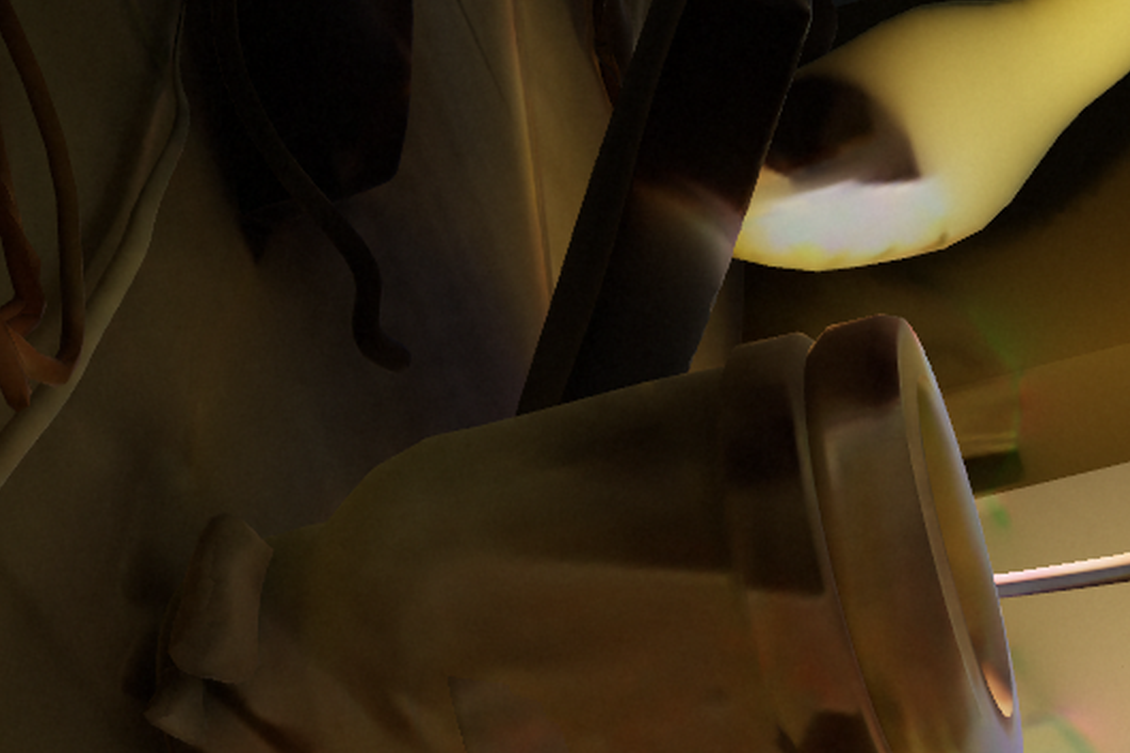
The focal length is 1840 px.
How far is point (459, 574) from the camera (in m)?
0.356
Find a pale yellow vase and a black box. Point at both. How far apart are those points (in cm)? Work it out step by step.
Pale yellow vase: pixel (919, 133), depth ≈ 85.4 cm
Black box: pixel (693, 199), depth ≈ 45.4 cm
Difference across the image ≈ 12.6 cm
Depth difference = 85.4 - 45.4 = 40.0 cm
Distance = √(difference across the image² + depth difference²) = √(12.6² + 40.0²) = 41.9 cm
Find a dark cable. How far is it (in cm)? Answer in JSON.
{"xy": [305, 195], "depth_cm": 42.7}
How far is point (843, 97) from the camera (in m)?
0.864
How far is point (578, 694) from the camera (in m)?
0.346
